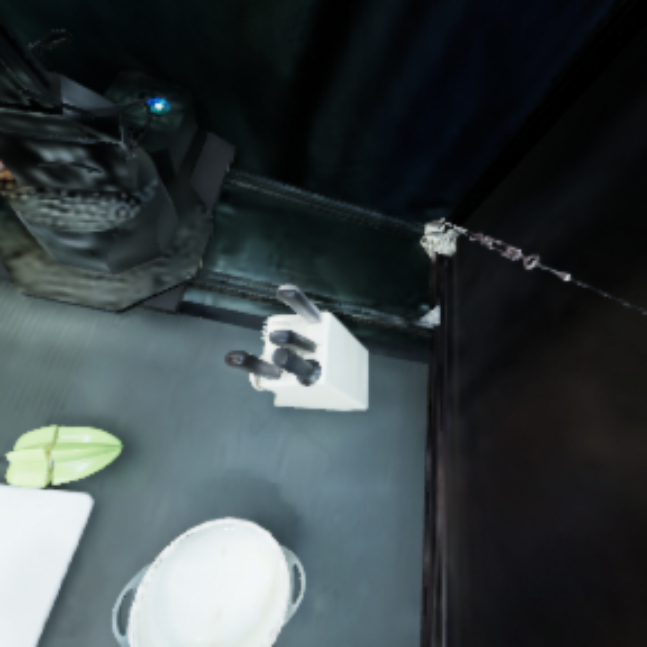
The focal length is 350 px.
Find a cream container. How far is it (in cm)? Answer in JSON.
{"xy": [189, 605], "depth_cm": 32.2}
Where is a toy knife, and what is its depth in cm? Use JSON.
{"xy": [297, 297], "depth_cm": 28.1}
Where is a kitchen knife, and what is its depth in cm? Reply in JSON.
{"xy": [302, 342], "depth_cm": 28.3}
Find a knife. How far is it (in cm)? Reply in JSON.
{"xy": [248, 362], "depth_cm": 27.0}
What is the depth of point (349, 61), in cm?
34.7
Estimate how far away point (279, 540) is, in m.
0.36
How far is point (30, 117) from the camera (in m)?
0.24
